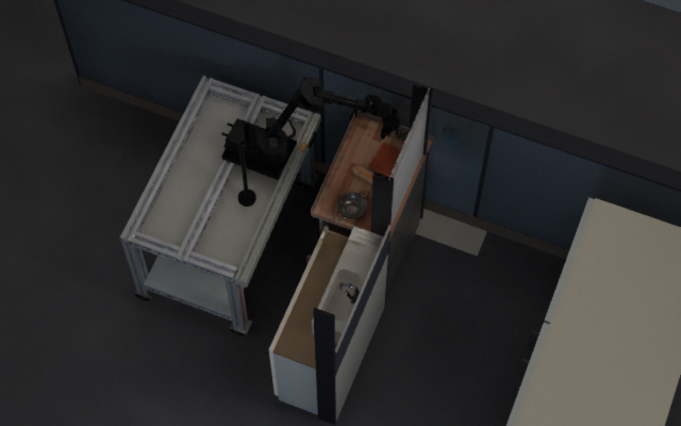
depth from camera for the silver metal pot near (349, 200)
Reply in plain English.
The silver metal pot near (349, 200) sits about 444 centimetres away.
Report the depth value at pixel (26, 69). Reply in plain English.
The depth is 529 centimetres.
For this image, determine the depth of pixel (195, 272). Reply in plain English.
Looks like 470 centimetres.
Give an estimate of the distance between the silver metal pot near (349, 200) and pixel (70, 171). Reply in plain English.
It comes to 121 centimetres.
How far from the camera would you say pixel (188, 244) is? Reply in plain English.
It's roughly 440 centimetres from the lens.
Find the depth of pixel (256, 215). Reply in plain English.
448 centimetres from the camera.
